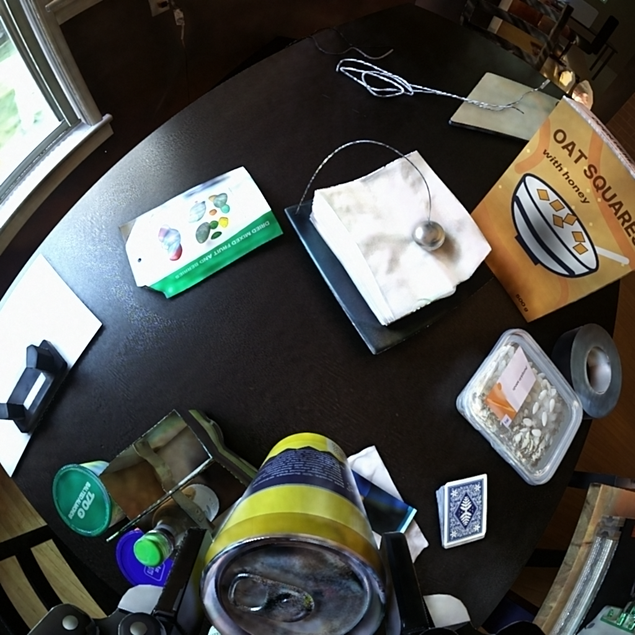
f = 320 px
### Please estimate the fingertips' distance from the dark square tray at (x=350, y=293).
around 317 mm

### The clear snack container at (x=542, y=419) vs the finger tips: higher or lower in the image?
higher

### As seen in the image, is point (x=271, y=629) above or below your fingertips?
below

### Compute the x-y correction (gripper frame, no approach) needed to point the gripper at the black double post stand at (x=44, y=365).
left 351 mm / down 27 mm

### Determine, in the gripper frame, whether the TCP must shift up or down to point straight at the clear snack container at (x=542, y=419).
down

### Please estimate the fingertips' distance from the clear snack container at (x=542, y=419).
around 379 mm

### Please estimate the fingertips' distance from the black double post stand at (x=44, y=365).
around 417 mm

